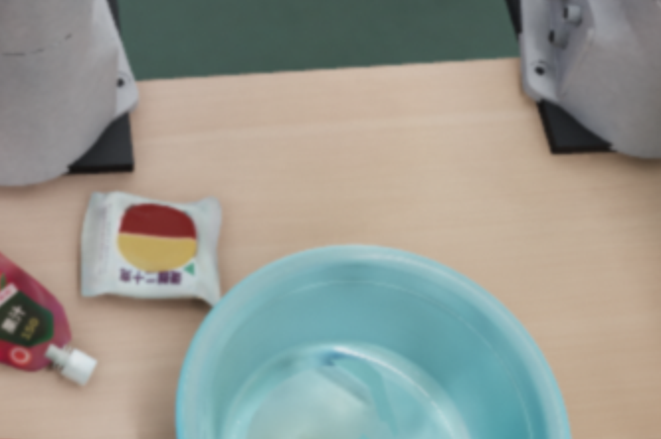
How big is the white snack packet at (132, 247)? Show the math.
Actual size ≈ 9.5 cm
Endpoints: (81, 245), (215, 251)
Apparent size = √((215 − 81)² + (251 − 245)²) = 134 px
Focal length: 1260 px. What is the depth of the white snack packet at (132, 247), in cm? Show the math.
Depth = focal length × actual size / apparent size = 1260 × 9.5 / 134 = 89.3 cm
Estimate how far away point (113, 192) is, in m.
0.897
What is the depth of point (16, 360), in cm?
84.1
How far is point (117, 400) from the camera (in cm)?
84.5
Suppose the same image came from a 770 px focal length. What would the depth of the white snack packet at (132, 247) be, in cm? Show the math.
Depth = focal length × actual size / apparent size = 770 × 9.5 / 134 = 54.6 cm
